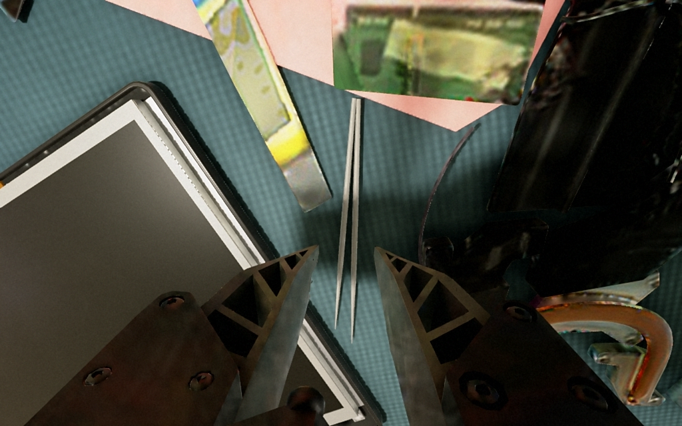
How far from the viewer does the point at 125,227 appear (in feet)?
0.421

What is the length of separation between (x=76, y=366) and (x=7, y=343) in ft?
0.123

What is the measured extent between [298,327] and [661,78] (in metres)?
0.155

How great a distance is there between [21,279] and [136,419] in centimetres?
16.8

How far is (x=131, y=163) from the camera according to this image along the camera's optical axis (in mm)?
118

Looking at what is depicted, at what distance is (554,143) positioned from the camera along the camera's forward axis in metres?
0.112

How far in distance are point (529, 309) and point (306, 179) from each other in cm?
9.2

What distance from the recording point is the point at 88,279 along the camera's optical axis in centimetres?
13.9

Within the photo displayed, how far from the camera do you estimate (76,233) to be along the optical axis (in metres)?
0.130

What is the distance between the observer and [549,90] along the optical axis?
0.345 ft

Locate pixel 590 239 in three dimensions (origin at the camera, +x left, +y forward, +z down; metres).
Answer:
(-0.100, 0.115, 0.011)

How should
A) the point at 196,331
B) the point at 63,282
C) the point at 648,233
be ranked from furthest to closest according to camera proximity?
the point at 63,282, the point at 648,233, the point at 196,331

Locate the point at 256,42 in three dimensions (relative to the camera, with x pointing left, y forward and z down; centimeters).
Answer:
(3.2, 10.7, -6.4)

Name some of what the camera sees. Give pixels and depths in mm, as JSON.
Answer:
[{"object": "steel tweezers", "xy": [355, 102], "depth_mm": 113}]

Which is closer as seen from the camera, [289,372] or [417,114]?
[417,114]

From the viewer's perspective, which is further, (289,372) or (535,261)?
(289,372)

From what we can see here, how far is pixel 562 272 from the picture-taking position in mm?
122

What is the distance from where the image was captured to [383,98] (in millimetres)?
113
